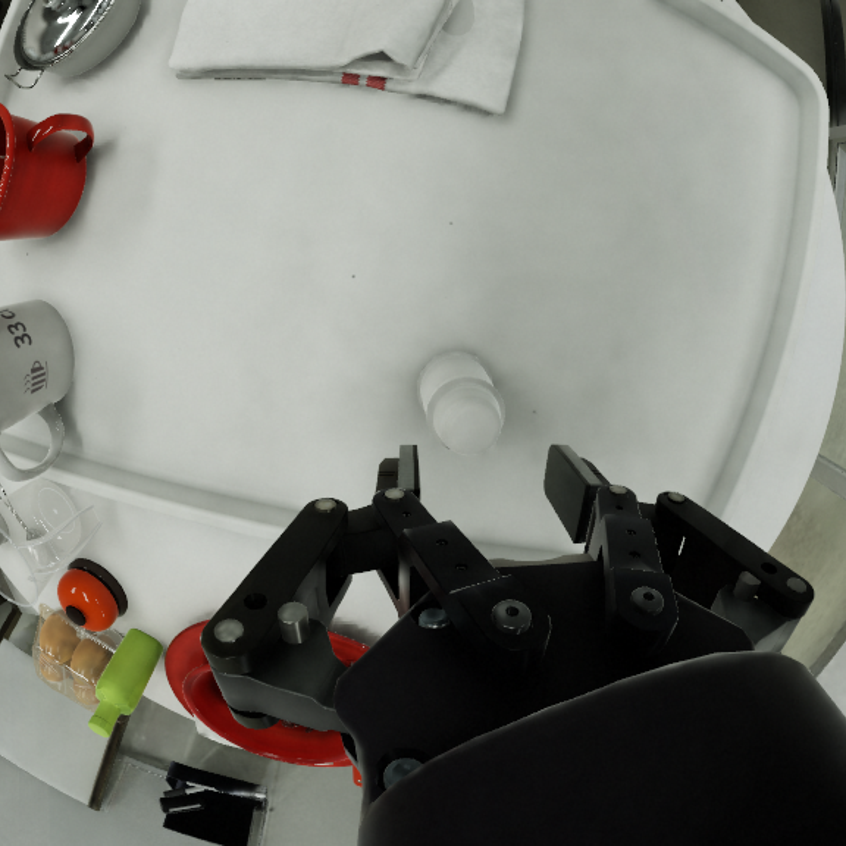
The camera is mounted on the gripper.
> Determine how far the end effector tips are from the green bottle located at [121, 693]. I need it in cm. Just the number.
36.8
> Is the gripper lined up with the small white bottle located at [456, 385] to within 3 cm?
yes
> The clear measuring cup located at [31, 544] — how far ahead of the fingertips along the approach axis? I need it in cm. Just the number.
2.6
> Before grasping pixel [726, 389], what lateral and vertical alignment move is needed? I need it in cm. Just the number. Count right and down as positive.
+20.9, -0.4
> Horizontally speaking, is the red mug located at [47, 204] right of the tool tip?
no
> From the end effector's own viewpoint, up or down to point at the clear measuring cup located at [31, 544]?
down
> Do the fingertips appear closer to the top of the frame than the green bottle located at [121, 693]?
yes
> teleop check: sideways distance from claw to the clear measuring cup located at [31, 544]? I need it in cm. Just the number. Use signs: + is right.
-28.3
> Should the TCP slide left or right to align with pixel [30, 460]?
left
